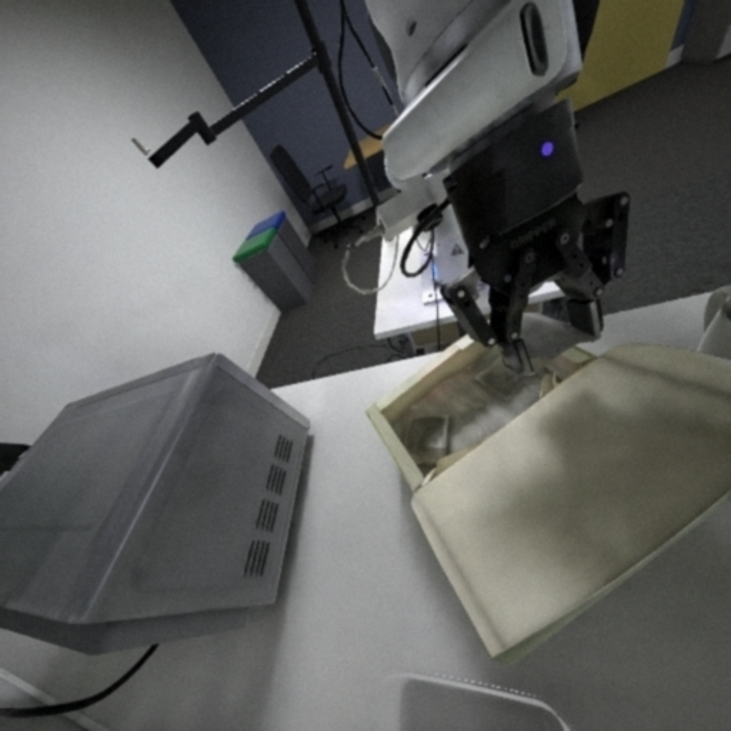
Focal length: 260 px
<question>between pixel column 4, row 434 and the grey microwave seen at column 126, row 524 which is further from camera</question>
<answer>The more distant is pixel column 4, row 434.</answer>
<question>Is pixel column 630, row 294 nearer the camera than the box seen at column 571, row 480 is?</question>
<answer>nope</answer>
<question>For this image, determine the depth of pixel column 420, row 460. No need to be exact.</question>
<answer>The camera is 36 cm from pixel column 420, row 460.</answer>
<question>Estimate how far from the lens the tea bag seen at column 544, row 340 is. No need to be exact.</question>
<answer>I'd estimate 23 cm.</answer>
